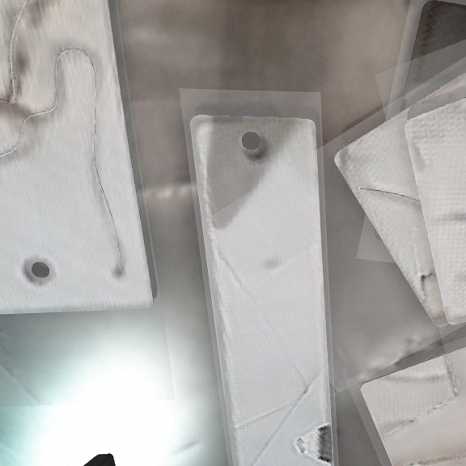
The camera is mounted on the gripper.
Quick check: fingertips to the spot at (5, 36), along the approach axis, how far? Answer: 4.6 cm
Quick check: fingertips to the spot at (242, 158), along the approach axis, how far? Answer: 4.6 cm
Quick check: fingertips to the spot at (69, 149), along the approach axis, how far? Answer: 4.6 cm
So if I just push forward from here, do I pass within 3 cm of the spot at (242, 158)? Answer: No
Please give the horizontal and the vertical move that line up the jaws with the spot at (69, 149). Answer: Left 5.2 cm, up 5.3 cm
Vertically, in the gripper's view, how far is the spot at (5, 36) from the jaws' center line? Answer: Up 7.9 cm
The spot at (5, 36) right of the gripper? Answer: No
